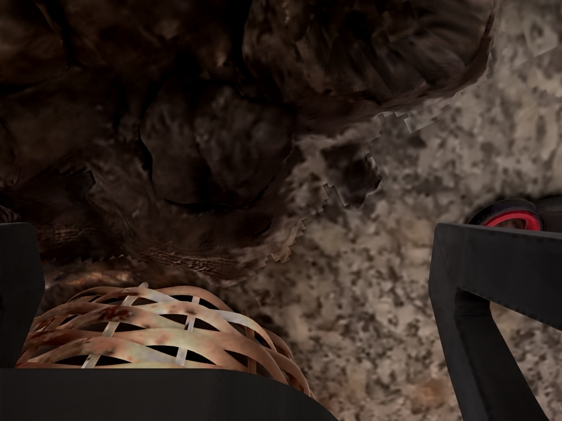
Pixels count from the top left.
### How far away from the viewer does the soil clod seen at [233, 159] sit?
184 mm

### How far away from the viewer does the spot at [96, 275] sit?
250 mm

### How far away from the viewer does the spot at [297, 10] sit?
175 mm

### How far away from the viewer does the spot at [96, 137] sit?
194 mm

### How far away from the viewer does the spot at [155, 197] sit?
202 mm

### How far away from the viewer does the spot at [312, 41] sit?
175 mm

